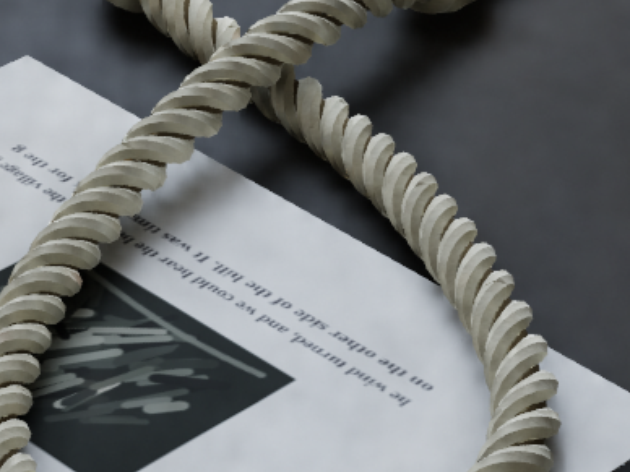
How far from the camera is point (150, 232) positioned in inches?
21.59

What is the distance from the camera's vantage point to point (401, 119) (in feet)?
1.938

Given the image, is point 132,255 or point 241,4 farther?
point 241,4

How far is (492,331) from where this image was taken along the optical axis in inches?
19.94

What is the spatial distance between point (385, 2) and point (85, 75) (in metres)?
0.064

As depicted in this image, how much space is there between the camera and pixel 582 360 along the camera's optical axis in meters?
0.521

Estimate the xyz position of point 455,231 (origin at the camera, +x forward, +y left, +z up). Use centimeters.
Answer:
(53.1, -2.6, 0.1)

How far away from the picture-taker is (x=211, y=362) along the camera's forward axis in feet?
1.684

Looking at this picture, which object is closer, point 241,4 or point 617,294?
point 617,294

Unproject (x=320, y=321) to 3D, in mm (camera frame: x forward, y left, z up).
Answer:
(525, -1, -16)

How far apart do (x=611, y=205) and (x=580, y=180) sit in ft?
0.034

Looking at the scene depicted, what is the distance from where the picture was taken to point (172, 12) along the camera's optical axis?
60.6 centimetres

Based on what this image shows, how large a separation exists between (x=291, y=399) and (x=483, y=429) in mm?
34

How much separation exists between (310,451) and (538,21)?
0.165m

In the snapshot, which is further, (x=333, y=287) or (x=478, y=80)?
(x=478, y=80)

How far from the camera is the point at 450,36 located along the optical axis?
0.620 metres

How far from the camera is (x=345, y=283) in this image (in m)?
0.535

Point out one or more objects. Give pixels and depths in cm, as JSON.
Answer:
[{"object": "beige rope", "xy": [51, 261], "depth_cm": 52.2}]
